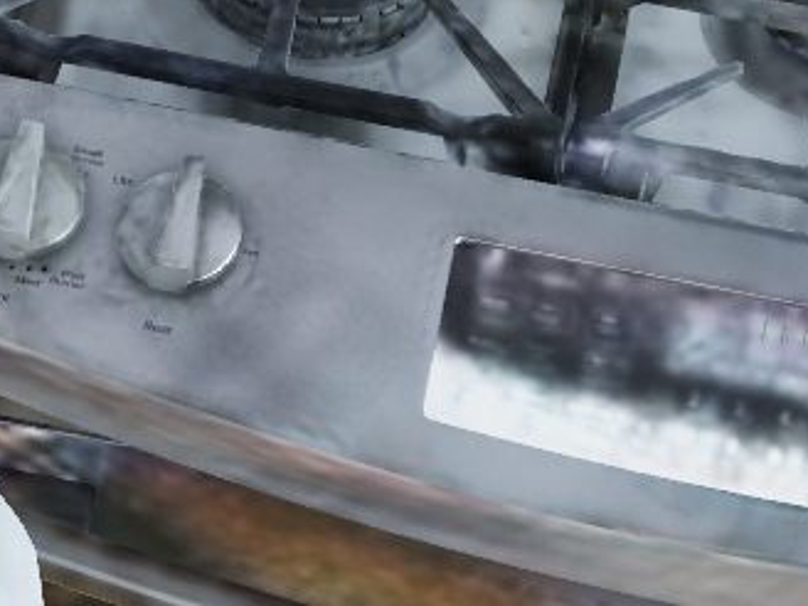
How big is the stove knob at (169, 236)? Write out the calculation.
Physical size ≈ 5.3 cm
Opposite edges: (125, 264), (232, 197)
Apparent size = √((232 - 125)² + (264 - 197)²) = 126 px
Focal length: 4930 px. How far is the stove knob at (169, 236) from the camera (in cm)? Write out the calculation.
Distance from the camera = focal length · physical size / apparent size = 4930 · 5.3 / 126 = 207.4 cm
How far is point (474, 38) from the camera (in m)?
2.140
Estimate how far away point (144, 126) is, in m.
2.097
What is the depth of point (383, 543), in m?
2.169
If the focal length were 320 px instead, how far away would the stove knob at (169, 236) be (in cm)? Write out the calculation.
Distance from the camera = focal length · physical size / apparent size = 320 · 5.3 / 126 = 13.5 cm
